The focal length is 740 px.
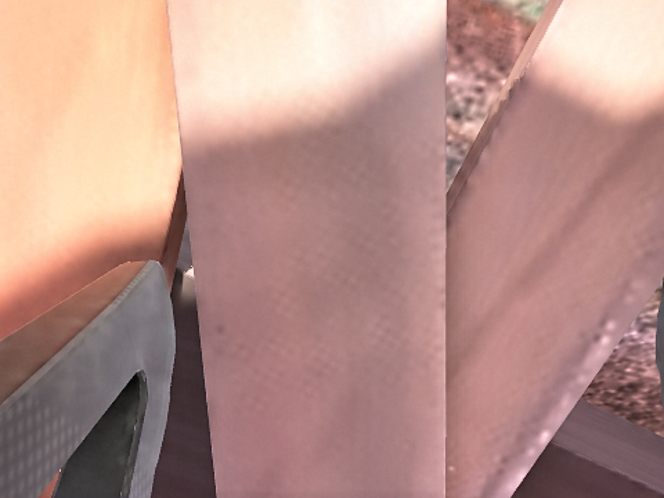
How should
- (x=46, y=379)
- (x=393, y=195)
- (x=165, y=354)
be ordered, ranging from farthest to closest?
1. (x=393, y=195)
2. (x=165, y=354)
3. (x=46, y=379)

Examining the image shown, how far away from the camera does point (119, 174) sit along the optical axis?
0.13 meters

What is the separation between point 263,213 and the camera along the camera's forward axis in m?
0.12

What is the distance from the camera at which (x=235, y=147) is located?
0.376 ft

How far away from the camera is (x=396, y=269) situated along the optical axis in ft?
0.40

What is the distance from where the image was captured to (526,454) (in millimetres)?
147

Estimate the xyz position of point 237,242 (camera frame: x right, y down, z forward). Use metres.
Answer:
(-0.015, -0.001, 0.120)

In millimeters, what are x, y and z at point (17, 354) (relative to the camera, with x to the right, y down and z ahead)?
(-28, 9, 67)

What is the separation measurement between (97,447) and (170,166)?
2.21 inches

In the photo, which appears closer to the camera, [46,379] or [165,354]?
[46,379]

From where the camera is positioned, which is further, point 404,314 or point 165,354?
point 404,314

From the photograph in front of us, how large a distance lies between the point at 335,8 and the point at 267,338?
5.4 centimetres

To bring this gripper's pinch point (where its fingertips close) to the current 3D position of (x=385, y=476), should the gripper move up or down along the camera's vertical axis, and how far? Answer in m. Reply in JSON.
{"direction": "down", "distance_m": 0.036}

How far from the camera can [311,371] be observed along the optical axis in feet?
0.42

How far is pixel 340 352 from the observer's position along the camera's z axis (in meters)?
0.13

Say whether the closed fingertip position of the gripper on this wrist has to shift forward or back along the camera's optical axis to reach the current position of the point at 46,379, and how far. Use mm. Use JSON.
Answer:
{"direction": "back", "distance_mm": 35}

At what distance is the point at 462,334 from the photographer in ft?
0.45

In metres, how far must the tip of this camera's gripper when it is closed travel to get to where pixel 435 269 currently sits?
0.02

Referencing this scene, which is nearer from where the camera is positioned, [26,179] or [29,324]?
[29,324]

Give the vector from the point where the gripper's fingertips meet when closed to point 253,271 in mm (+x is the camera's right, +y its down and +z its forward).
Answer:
(-24, -2, 24)

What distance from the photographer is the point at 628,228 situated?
5.17 inches

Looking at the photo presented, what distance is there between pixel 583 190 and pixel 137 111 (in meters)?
0.08

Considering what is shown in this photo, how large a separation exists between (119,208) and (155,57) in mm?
27

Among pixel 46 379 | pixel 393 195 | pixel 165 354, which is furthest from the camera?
pixel 393 195

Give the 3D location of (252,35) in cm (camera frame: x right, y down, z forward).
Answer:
(-1.2, -3.1, 10.9)

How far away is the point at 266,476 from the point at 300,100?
0.07 metres
